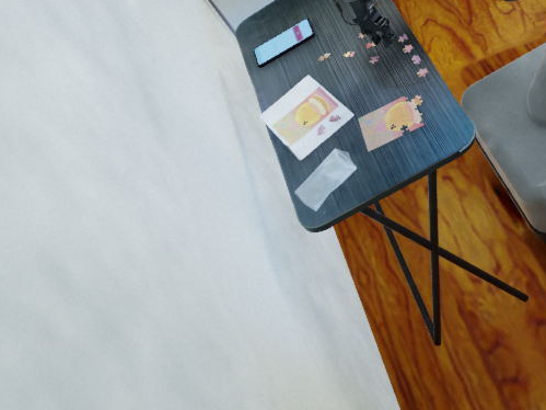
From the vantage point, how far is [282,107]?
171.2 centimetres

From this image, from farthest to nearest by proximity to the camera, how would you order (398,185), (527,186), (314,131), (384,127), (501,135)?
(501,135)
(527,186)
(314,131)
(384,127)
(398,185)

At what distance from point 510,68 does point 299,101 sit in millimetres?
720

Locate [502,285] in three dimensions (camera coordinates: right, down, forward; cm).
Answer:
(58.4, 20.5, 188.4)

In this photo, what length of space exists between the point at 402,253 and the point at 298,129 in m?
0.740

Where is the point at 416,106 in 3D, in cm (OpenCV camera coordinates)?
(28.9, -19.8, 149.9)

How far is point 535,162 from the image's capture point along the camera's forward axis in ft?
6.031

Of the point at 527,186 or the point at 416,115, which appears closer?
the point at 416,115

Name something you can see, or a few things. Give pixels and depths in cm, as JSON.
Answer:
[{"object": "partly assembled puzzle", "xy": [385, 116], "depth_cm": 152.7}, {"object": "clear plastic bag", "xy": [329, 177], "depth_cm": 150.4}, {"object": "white reference picture sheet", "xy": [306, 113], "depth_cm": 165.9}, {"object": "phone", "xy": [277, 49], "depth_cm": 183.9}]

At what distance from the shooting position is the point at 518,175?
1.845 m

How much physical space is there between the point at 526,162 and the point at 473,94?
0.310 meters

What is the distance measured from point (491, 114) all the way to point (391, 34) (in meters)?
0.557

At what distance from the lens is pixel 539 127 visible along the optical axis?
189.2 centimetres

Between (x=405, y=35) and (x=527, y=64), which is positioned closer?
(x=405, y=35)

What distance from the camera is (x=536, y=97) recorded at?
1.869 meters

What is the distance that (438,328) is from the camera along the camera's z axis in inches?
76.66

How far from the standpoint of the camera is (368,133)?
152.6 centimetres

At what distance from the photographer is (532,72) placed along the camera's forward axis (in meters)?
2.010
